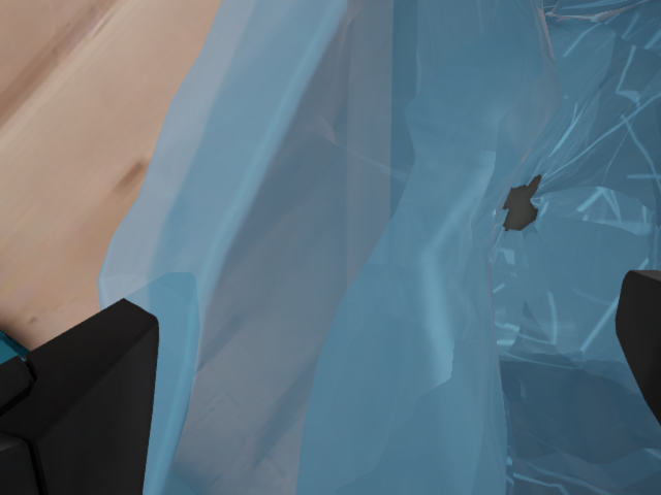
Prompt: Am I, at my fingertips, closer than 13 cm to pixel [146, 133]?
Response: no

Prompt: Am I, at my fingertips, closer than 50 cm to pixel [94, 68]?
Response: yes

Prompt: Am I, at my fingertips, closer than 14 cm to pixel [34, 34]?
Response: no

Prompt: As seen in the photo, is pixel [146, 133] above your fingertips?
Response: yes

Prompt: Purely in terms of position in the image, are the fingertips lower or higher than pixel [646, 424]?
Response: higher

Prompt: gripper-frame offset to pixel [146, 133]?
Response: 8.6 cm left, 2.5 cm down and 17.9 cm forward

